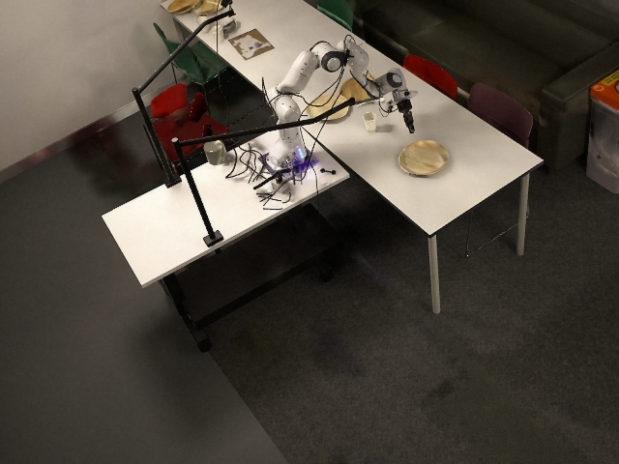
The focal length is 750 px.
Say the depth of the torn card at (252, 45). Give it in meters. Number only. 4.88
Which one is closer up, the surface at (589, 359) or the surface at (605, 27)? surface at (589, 359)
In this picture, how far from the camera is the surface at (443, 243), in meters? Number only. 4.48
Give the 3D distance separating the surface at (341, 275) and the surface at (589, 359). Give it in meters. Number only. 1.44
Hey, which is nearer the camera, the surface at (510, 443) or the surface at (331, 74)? surface at (510, 443)
